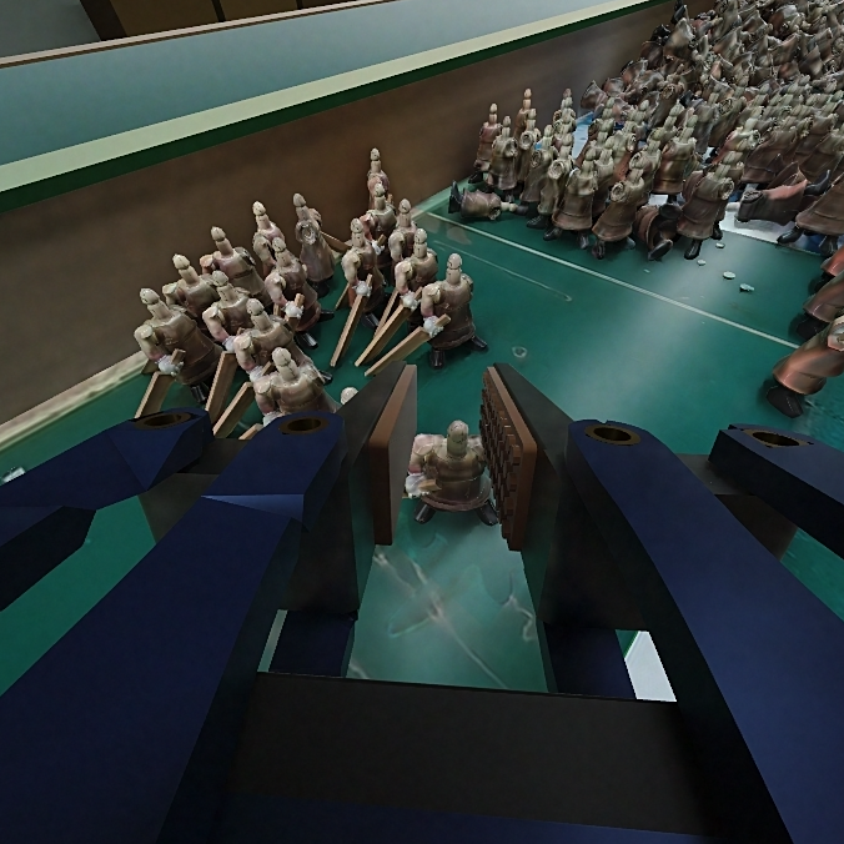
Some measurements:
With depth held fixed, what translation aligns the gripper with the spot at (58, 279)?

Correction is 207 mm left and 34 mm up.

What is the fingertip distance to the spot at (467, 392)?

approx 97 mm

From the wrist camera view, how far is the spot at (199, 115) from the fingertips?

Roughly 261 mm.

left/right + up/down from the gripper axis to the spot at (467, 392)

Move the gripper 12 mm right and 26 mm down.

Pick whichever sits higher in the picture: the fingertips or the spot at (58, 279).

The spot at (58, 279) is higher in the picture.

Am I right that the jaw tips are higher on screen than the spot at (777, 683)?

Yes.

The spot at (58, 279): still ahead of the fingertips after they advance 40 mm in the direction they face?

yes

